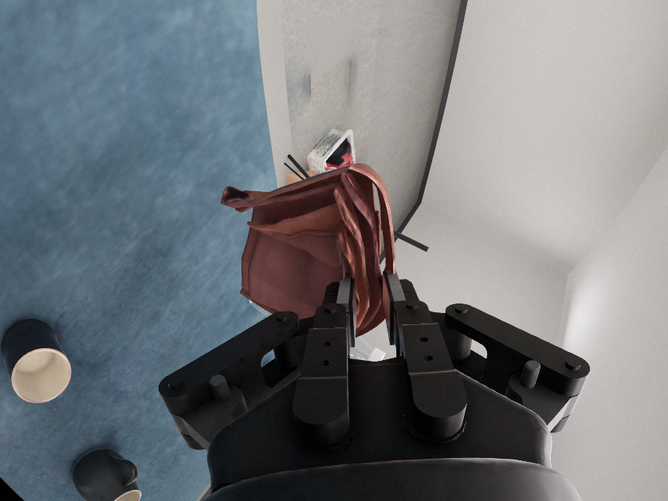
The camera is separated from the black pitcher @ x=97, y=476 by 22.8 cm.
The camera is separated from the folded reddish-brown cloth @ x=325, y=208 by 14.8 cm.
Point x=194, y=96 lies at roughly 23.0 cm from the camera.
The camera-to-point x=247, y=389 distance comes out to 9.6 cm.
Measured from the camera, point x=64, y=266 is 18.6 cm away.
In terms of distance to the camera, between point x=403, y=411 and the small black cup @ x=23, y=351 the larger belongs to the small black cup @ x=23, y=351.
